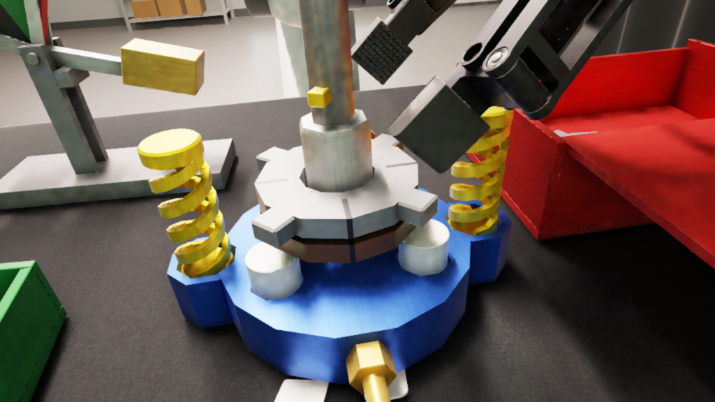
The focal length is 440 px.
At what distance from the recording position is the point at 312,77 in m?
0.136

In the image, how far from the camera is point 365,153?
14.9 cm

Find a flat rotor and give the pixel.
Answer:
(396, 183)

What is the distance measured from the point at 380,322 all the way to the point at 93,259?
154 mm

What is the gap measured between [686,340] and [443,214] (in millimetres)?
96

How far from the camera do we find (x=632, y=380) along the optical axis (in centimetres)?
14.3

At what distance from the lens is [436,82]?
10.8 cm

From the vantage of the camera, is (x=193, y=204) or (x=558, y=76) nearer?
(x=558, y=76)

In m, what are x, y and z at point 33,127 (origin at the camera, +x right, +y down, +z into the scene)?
(-0.271, -0.062, 0.367)

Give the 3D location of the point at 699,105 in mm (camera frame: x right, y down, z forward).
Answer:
(226, -63, 290)

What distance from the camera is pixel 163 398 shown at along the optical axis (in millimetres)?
148

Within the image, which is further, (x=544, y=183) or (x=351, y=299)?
(x=544, y=183)

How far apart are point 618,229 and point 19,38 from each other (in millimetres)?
315

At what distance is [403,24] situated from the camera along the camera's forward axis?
169 mm

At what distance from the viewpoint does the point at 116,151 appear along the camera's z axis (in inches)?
11.32

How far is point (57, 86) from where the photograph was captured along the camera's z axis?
0.234 metres

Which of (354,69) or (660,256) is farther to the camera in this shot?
(354,69)

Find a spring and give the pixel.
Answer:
(188, 160)

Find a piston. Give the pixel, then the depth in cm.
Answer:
(417,248), 15.0 cm

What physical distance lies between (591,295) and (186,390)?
15.6 centimetres
